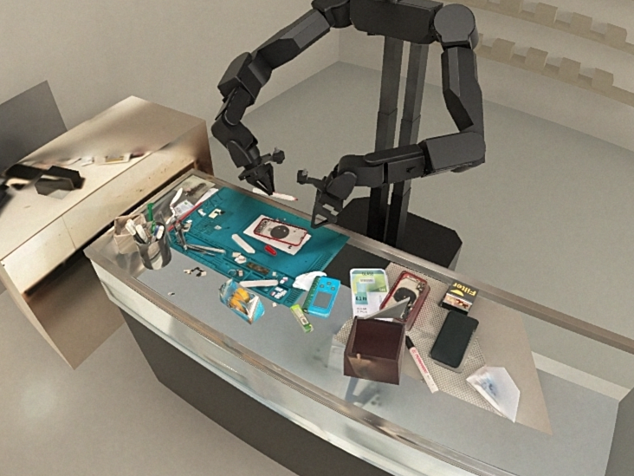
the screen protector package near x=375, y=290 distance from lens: 110.7 cm
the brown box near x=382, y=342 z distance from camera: 99.6 cm
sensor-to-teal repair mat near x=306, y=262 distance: 119.4 cm
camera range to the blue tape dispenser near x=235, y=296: 105.0 cm
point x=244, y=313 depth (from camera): 103.1 cm
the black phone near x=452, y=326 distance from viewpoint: 101.8 cm
